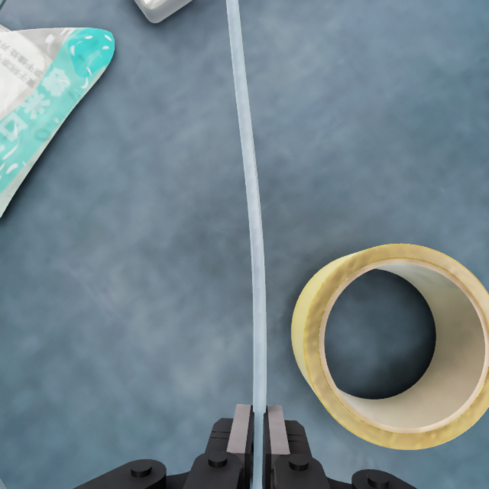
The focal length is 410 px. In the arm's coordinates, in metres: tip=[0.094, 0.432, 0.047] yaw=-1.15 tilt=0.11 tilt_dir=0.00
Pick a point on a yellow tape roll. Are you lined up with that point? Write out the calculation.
Yellow tape roll: at (399, 416)
Going straight down, the gripper lands at: (251, 372)
Error right in the image: about 0.079 m
Error up in the image: about -0.015 m
Image right, in the arm's axes = (cos(yaw), sin(yaw)) = (cos(-1.15), sin(-1.15)) = (0.408, -0.913)
Image up, in the arm's axes = (-sin(yaw), cos(yaw)) = (0.913, 0.408)
Move = error right * image right + error up * image up = 0.079 * (0.408, -0.913) + (-0.015) * (0.913, 0.408) = (0.019, -0.078) m
Goal = tip + move = (0.094, 0.432) + (0.019, -0.078) = (0.113, 0.354) m
Length of the move = sqrt(0.019^2 + (-0.078)^2) = 0.080 m
Lined up (within 0.02 m)? 0.080 >= 0.02, so no
